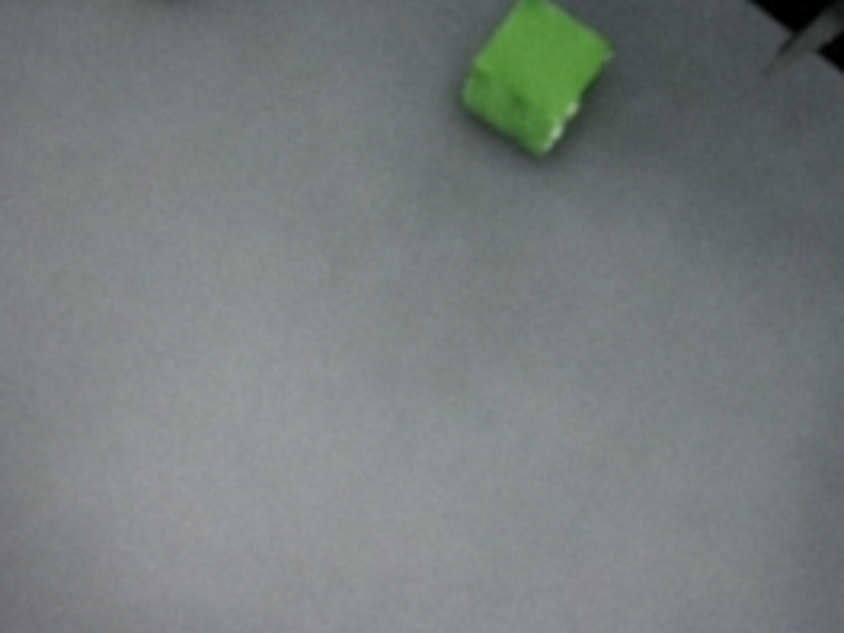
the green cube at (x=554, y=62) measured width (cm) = 6.3
